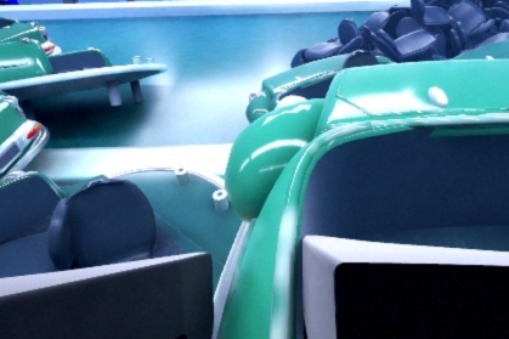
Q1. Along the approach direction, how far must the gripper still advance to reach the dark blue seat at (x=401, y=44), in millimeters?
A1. 379 mm

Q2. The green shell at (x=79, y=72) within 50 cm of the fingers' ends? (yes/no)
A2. Yes

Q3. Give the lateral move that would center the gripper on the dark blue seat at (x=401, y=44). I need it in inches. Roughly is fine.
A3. 4 in to the right

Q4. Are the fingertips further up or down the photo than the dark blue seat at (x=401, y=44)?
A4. Down

